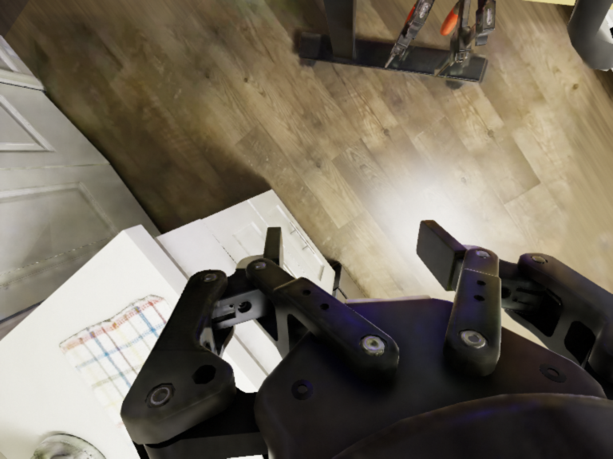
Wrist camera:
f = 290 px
### Tell me if the point at [157, 402] is beyond 10 centimeters from the camera. Answer in JSON.
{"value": false}

### Give me the depth of the drawer at [320, 265]. (in cm) Answer in JSON.
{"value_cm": 116.4}

### Estimate depth: the point at [21, 179]. (in cm) Answer in JSON.
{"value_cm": 100.2}

### How far does the point at [244, 215] sit from the point at [21, 179]? (in cm) Answer in JSON.
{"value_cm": 84.2}

### checking depth order, the point at [411, 115] or the point at [603, 380] nearer the camera? Answer in JSON.
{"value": "point at [603, 380]"}

### Calculate the distance from the drawer at [320, 265] to the point at [170, 106]. (in cm) Answer in JSON.
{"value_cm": 98.6}

